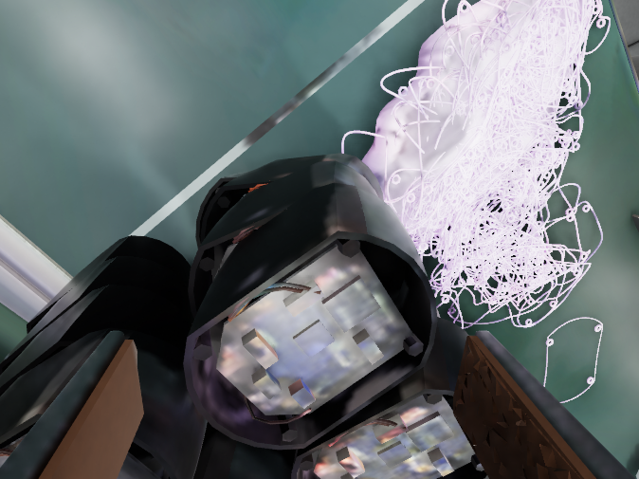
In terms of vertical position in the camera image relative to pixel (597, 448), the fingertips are further up.
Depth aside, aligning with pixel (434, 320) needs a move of 45 mm right and 2 mm up.
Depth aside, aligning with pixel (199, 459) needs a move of 36 mm left and 62 mm down.
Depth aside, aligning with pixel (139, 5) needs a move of 75 mm left and 114 mm up.
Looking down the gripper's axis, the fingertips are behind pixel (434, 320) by 23 mm.
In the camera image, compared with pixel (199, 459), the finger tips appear higher.
